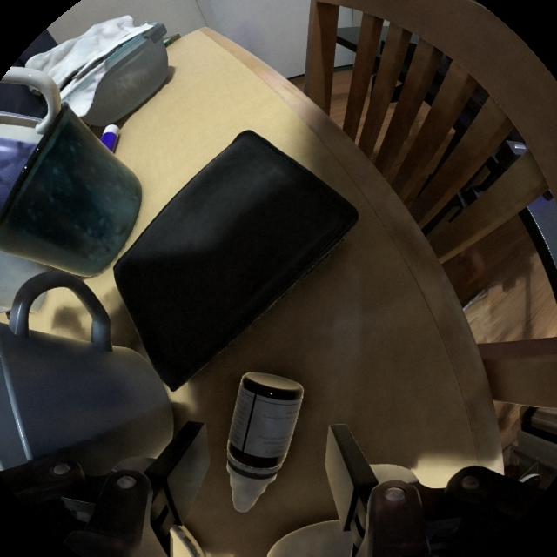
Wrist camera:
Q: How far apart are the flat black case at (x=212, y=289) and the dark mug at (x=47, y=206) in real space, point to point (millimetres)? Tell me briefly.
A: I get 103 mm.
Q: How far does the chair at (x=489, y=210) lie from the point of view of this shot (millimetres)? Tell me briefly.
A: I'd say 104 mm.
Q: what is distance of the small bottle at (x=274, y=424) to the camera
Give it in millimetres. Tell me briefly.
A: I'd say 75 mm.
